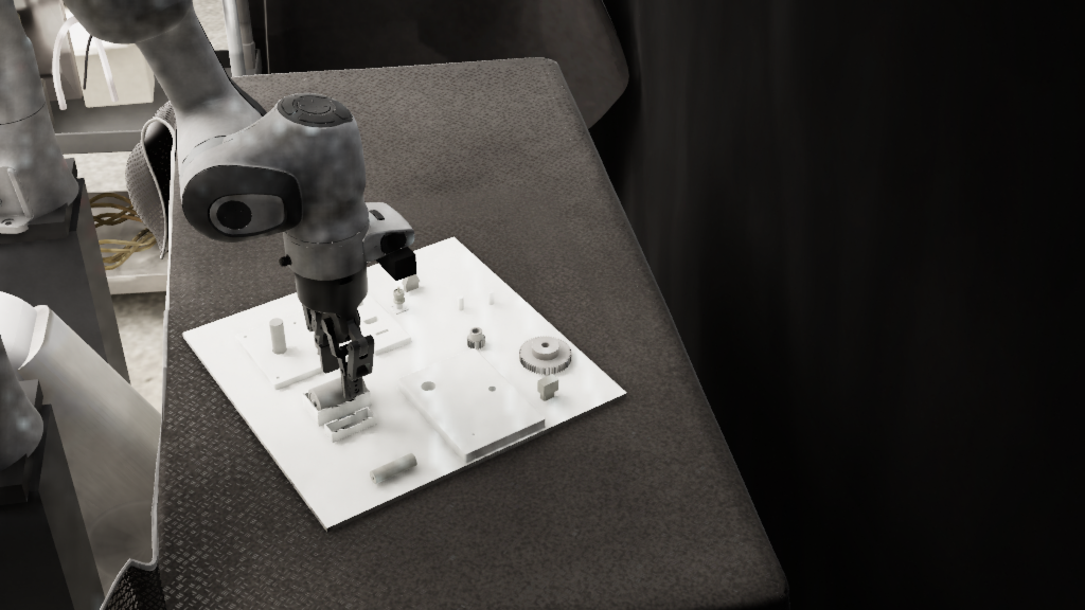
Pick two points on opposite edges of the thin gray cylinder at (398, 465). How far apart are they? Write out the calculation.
True span ≈ 5.2 cm
Opposite edges: (370, 478), (415, 458)
Apparent span = √((415 - 370)² + (478 - 458)²) = 49 px
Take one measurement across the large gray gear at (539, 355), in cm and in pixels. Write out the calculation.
True span ≈ 6.1 cm
Opposite edges: (519, 355), (571, 355)
Apparent span = 571 - 519 = 52 px
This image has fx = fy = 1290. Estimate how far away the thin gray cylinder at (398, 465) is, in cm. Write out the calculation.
Distance = focal length · true span / apparent span = 1290 · 5.2 / 49 = 136.9 cm
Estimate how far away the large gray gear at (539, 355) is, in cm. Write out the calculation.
Distance = focal length · true span / apparent span = 1290 · 6.1 / 52 = 151.3 cm
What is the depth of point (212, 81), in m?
1.27
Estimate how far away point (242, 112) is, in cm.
129.4
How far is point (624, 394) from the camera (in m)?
1.49
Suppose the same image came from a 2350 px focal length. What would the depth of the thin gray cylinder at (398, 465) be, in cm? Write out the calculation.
Distance = focal length · true span / apparent span = 2350 · 5.2 / 49 = 249.4 cm
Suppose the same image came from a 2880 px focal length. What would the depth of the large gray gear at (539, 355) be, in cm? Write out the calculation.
Distance = focal length · true span / apparent span = 2880 · 6.1 / 52 = 337.8 cm
